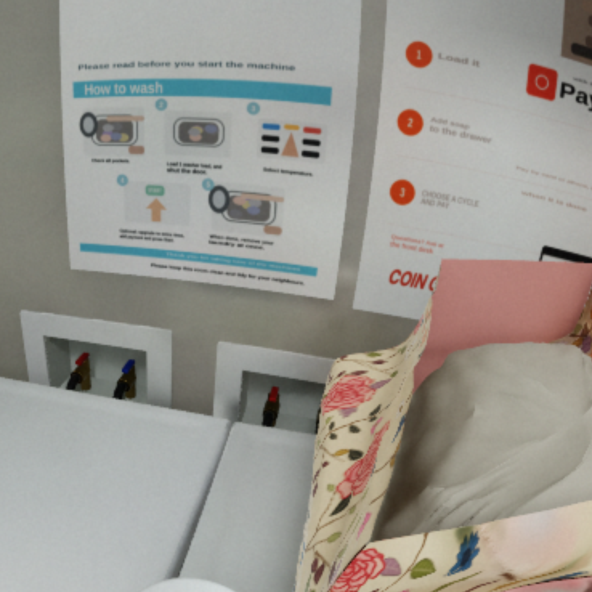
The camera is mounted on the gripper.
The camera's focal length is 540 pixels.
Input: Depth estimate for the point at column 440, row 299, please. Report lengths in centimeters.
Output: 48.0
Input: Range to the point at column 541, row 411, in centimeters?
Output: 28.5
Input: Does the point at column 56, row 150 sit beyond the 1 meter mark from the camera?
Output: no
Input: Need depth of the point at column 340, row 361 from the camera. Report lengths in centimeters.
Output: 49.1
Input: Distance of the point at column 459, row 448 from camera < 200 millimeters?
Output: no
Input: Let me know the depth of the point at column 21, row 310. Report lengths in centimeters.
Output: 82.5
